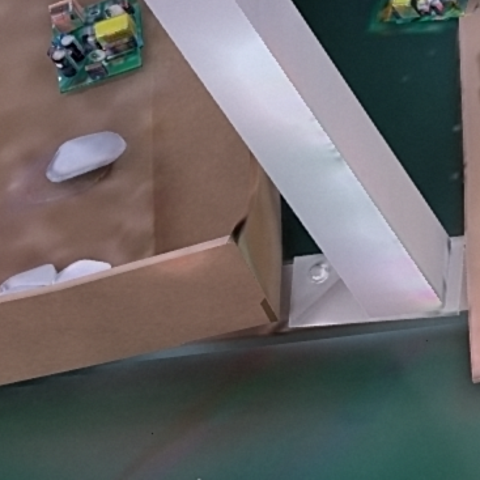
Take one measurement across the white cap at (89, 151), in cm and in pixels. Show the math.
Physical size ≈ 4.0 cm
Endpoints: (47, 167), (122, 139)
Size in pixels = √((122 - 47)² + (167 - 139)²) = 80 px
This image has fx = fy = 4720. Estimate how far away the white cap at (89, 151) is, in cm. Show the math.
Distance from the camera = focal length × physical size / size in pixels = 4720 × 4.0 / 80 = 236.0 cm
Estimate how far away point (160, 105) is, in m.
2.283
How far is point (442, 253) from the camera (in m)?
2.153
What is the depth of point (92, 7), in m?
2.330
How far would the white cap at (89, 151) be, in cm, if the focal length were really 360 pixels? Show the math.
Distance from the camera = focal length × physical size / size in pixels = 360 × 4.0 / 80 = 18.0 cm
